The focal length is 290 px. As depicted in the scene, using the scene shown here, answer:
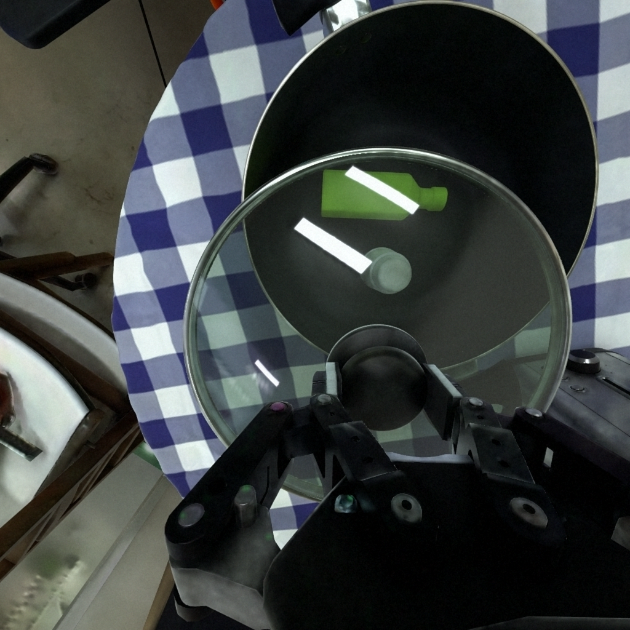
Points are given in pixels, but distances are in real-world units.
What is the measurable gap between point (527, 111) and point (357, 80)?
134 millimetres

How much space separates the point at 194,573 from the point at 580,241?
27.9 centimetres

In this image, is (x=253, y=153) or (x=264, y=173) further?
(x=264, y=173)

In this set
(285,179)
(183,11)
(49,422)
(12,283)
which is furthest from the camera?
(183,11)

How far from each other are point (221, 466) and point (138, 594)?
1192 mm

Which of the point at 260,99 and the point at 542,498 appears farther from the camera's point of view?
the point at 260,99

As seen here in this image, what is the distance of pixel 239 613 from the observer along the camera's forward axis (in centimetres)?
6.4

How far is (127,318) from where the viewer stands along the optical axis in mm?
339

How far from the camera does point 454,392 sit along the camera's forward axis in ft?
0.41

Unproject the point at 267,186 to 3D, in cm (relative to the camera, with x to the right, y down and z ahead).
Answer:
(-2.6, -7.2, 16.3)

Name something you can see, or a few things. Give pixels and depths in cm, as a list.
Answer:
- office chair (7, 187): 90.0 cm

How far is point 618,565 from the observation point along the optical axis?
0.06 meters

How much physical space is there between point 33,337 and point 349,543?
892 millimetres

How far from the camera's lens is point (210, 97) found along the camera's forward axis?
11.15 inches

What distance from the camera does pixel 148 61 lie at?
921mm

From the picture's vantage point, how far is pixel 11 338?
541mm

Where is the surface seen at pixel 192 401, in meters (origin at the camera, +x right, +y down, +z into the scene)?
(-0.153, 0.108, 0.364)

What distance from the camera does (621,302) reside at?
12.45 inches
